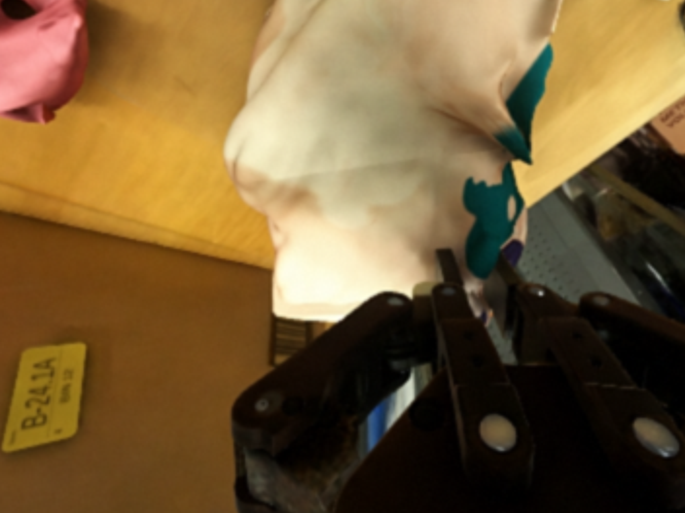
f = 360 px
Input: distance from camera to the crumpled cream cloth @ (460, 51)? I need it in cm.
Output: The depth is 10.7 cm.
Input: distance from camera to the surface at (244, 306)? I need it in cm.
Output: The depth is 31.9 cm.
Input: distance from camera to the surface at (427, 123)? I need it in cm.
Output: The depth is 12.8 cm.
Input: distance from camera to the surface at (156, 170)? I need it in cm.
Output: The depth is 25.5 cm.
